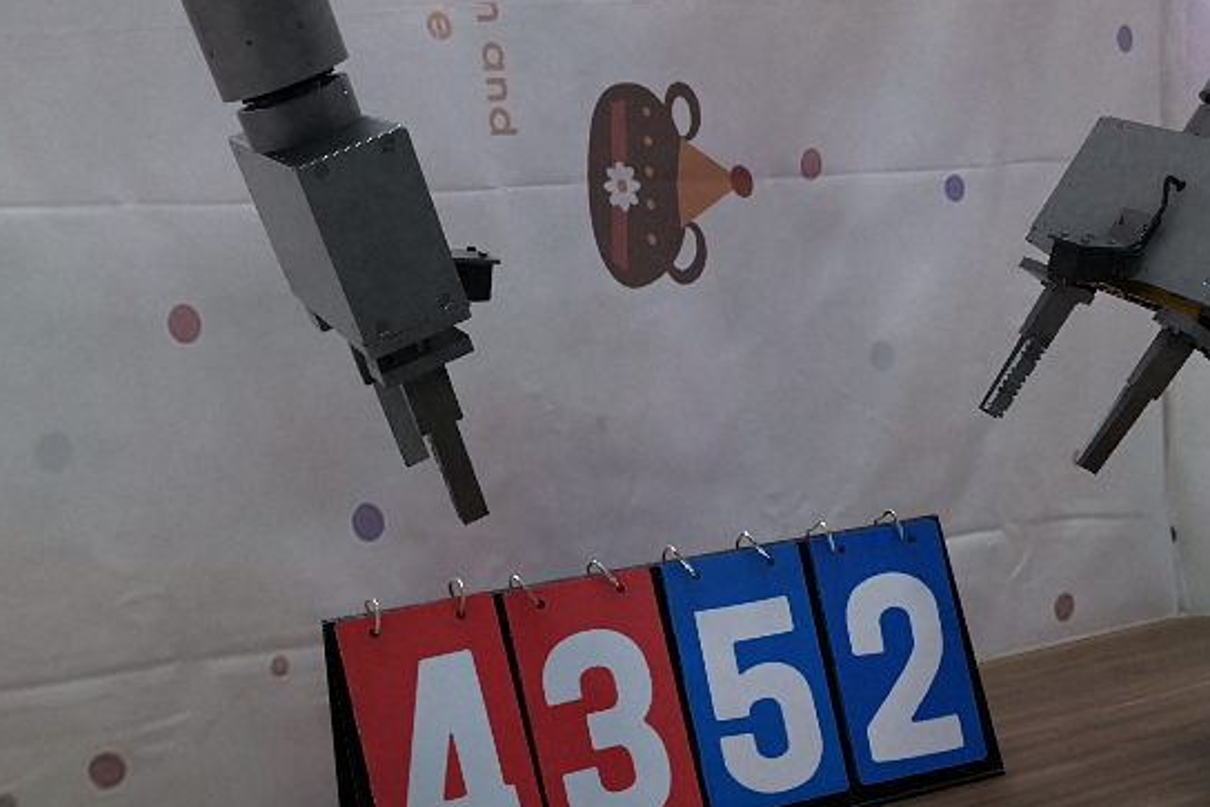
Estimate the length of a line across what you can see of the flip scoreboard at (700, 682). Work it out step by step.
Physical size ~ 36.2 cm
Opposite edges: (336, 774), (964, 617)
Apparent size = sqrt((964 - 336)**2 + (774 - 617)**2) = 647 px
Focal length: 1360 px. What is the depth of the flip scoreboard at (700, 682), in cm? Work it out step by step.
Distance from the camera = focal length * physical size / apparent size = 1360 * 36.2 / 647 = 76.1 cm
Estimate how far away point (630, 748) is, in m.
0.70
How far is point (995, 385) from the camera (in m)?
0.75
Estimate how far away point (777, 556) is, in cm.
74.6
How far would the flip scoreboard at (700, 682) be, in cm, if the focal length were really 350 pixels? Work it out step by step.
Distance from the camera = focal length * physical size / apparent size = 350 * 36.2 / 647 = 19.6 cm
